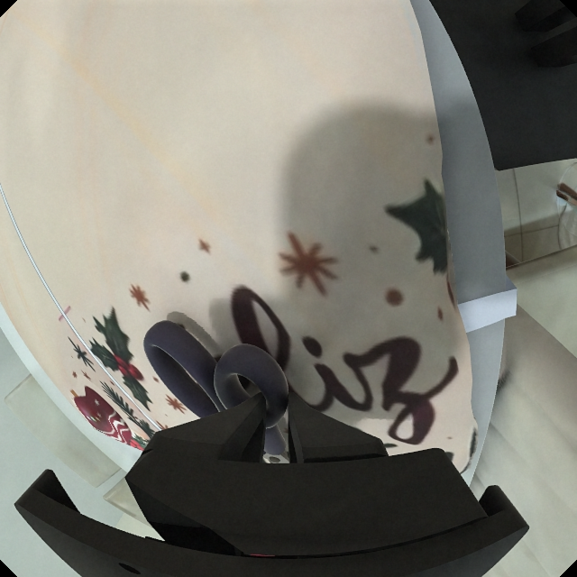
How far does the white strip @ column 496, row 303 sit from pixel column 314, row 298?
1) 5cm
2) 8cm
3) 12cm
2
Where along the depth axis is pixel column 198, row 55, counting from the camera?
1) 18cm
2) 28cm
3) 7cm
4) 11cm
3
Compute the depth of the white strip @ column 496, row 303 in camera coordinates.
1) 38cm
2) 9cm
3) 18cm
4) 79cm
2
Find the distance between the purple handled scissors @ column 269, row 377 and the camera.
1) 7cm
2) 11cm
2
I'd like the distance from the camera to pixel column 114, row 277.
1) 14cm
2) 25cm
1
